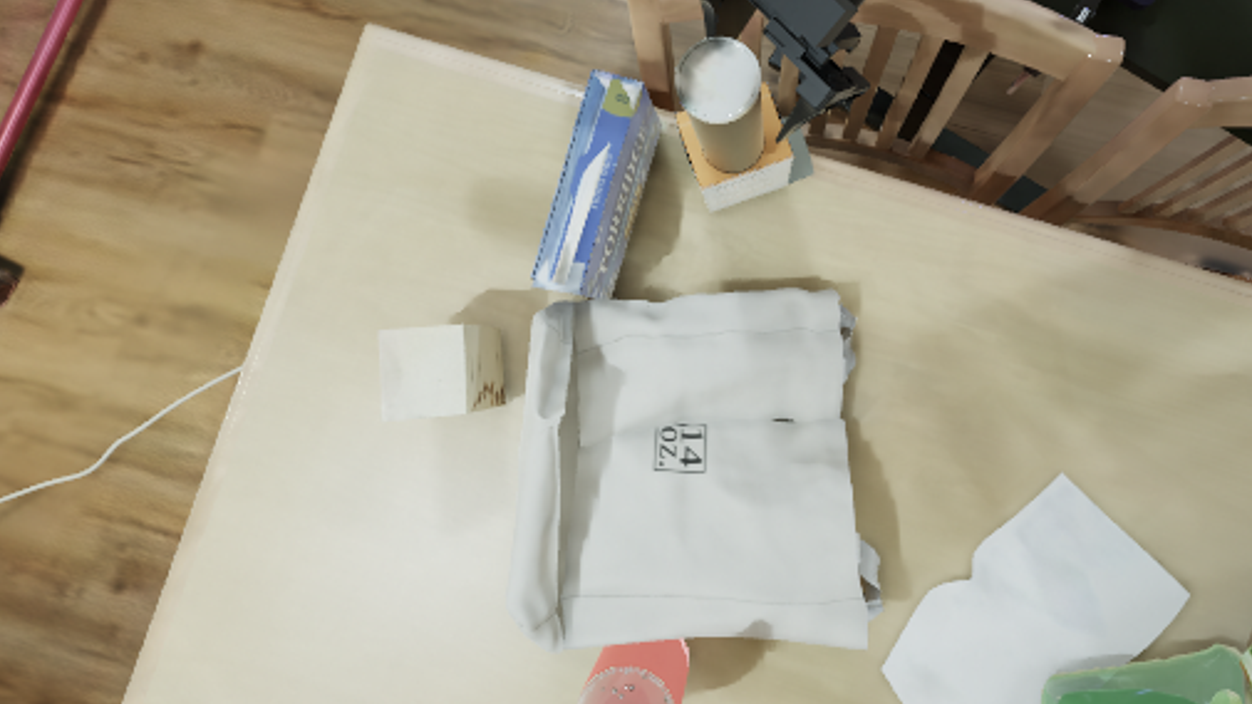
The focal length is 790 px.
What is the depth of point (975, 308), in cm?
79.1
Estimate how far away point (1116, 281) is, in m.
0.788
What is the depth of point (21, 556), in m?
1.566
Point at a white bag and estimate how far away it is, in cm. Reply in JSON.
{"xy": [653, 534], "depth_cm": 70.4}
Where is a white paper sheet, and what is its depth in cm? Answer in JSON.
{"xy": [1077, 606], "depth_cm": 75.9}
